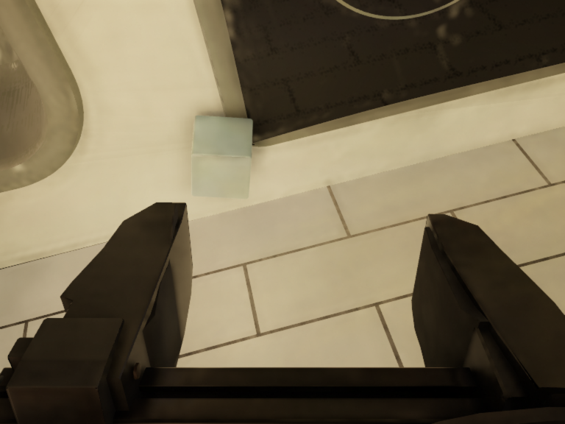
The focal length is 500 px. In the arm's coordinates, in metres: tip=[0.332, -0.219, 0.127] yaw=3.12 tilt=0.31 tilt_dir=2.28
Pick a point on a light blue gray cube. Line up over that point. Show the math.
Light blue gray cube: pixel (229, 144)
Spot straight below the gripper: (236, 38)
Error right in the image ≈ -0.007 m
Error up in the image ≈ -0.034 m
Image right, in the arm's axes = (cos(yaw), sin(yaw)) = (cos(3.12), sin(3.12)) = (-1.000, 0.022)
Image up, in the arm's axes = (-sin(yaw), cos(yaw)) = (-0.022, -1.000)
Move = error right × image right + error up × image up = -0.007 × (-1.000, 0.022) + (-0.034) × (-0.022, -1.000) = (0.008, 0.034) m
Goal = tip + move = (0.332, -0.219) + (0.008, 0.034) = (0.340, -0.185) m
Length of the move = √(0.008² + 0.034²) = 0.035 m
Lined up before moving (within 0.02 m)? 0.035 ≥ 0.02, so no
